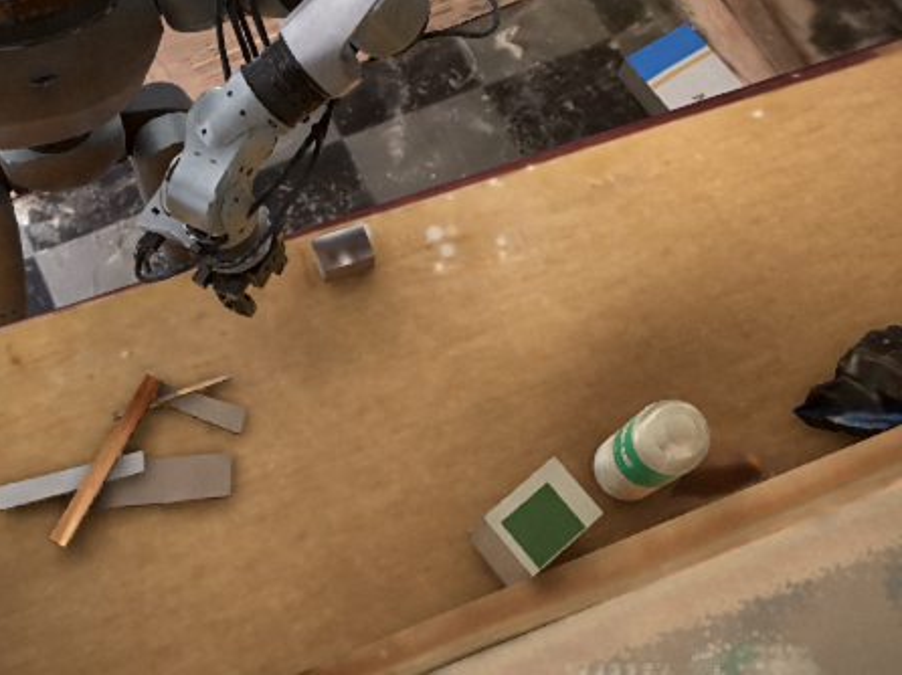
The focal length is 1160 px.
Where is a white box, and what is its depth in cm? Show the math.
Location: (514, 536)
Edge pixels: (507, 496), (558, 554)
Span in the image = √((558 - 507)² + (554 - 496)²) = 77 px
Physical span ≈ 6.1 cm
Depth = focal length · physical span / span in the image = 1160 · 6.1 / 77 = 91.9 cm
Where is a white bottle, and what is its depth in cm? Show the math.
Location: (636, 471)
Edge pixels: (632, 418), (670, 482)
Span in the image = √((670 - 632)² + (482 - 418)²) = 74 px
Physical span ≈ 6.3 cm
Depth = focal length · physical span / span in the image = 1160 · 6.3 / 74 = 98.8 cm
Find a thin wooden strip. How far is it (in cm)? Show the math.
Location: (63, 528)
Edge pixels: (57, 543), (155, 377)
Span in the image = √((155 - 57)² + (543 - 377)²) = 193 px
Physical span ≈ 16.4 cm
Depth = focal length · physical span / span in the image = 1160 · 16.4 / 193 = 98.6 cm
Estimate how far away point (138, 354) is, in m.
1.073
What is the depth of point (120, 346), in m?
1.074
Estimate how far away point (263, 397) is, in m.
1.071
